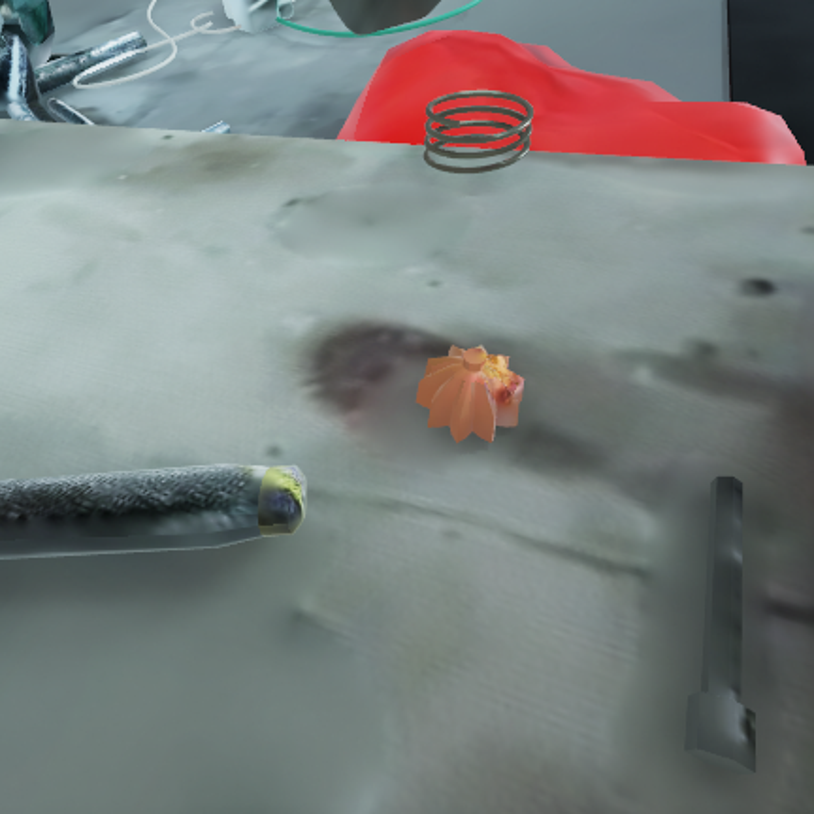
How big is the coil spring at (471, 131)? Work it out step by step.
Real size ≈ 4.2 cm
Opposite edges: (426, 131), (531, 131)
Apparent size = 531 - 426 = 105 px
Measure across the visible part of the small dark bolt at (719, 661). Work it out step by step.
Real size ≈ 5.9 cm
Opposite edges: (719, 477), (719, 766)
Apparent size = 766 - 477 = 289 px
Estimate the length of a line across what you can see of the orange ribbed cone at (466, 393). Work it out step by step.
Real size ≈ 2.9 cm
Opposite edges: (416, 393), (521, 393)
Apparent size = 521 - 416 = 105 px
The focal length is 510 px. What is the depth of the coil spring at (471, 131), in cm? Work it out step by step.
Distance from the camera = focal length × real size / apparent size = 510 × 4.2 / 105 = 20.4 cm
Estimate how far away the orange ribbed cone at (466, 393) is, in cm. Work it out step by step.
Distance from the camera = focal length × real size / apparent size = 510 × 2.9 / 105 = 14.1 cm
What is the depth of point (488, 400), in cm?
13.1
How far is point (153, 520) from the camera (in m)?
0.110
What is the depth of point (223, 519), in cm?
10.9
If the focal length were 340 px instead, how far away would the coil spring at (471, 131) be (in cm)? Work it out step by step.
Distance from the camera = focal length × real size / apparent size = 340 × 4.2 / 105 = 13.6 cm
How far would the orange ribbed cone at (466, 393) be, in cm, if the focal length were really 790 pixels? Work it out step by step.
Distance from the camera = focal length × real size / apparent size = 790 × 2.9 / 105 = 21.8 cm
